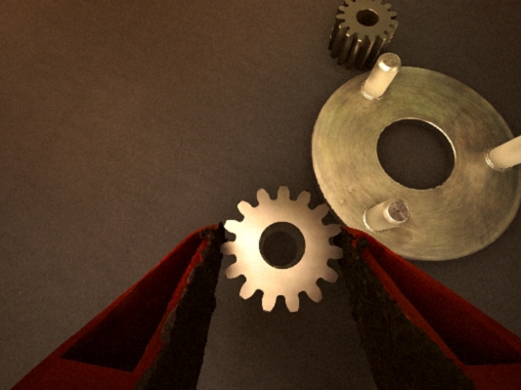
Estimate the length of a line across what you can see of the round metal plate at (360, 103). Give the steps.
Real span ≈ 13.7 cm
Edge pixels: (321, 109), (515, 216)
Span in the image = sqrt((515 - 321)^2 + (216 - 109)^2) = 222 px
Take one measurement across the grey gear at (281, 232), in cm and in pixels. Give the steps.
Real span ≈ 3.6 cm
Edge pixels: (281, 185), (281, 294)
Span in the image = 294 - 185 = 109 px
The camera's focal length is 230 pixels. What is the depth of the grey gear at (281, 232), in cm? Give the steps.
Depth = focal length * real span / span in the image = 230 * 3.6 / 109 = 7.6 cm
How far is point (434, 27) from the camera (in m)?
0.189
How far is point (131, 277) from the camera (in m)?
0.140
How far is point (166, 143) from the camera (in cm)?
16.2
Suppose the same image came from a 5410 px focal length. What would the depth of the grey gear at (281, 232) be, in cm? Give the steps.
Depth = focal length * real span / span in the image = 5410 * 3.6 / 109 = 178.7 cm
